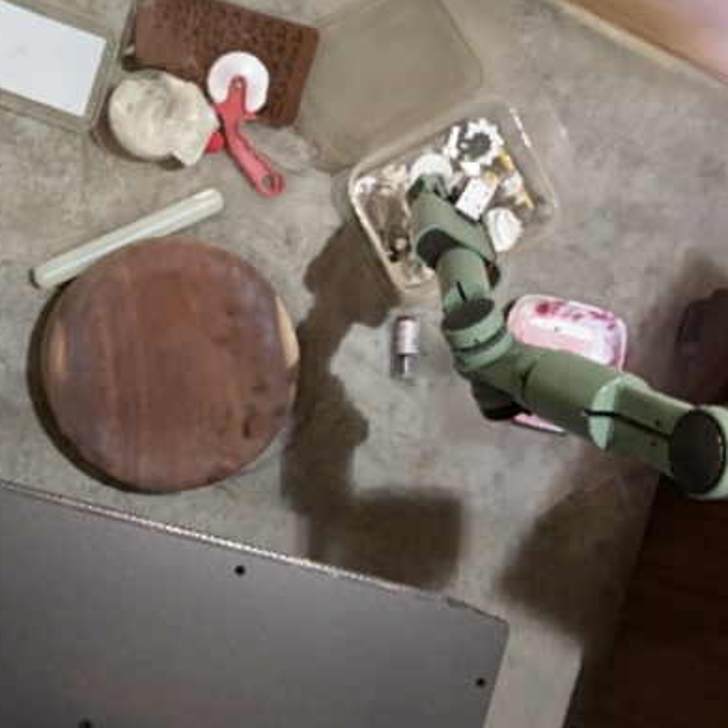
The depth of the round wooden board at <187, 368> is 1.45 metres.
In camera coordinates, the brown silicone alphabet mold at <189, 45> has a depth of 1.49 metres.
Comparing how far the red pizza cutter at <247, 96> and the spot at <178, 646> are from the camera, the farther is the red pizza cutter at <247, 96>.
The camera is separated from the spot at <680, 407> by 0.96 metres.
Between the spot at <480, 333> and the spot at <142, 280>, the one closer to the camera is the spot at <480, 333>.
The round wooden board at <187, 368> lies at a distance from the red pizza cutter at <247, 96> of about 0.32 metres.
The spot at <553, 379> has a depth from the camera of 1.07 metres.
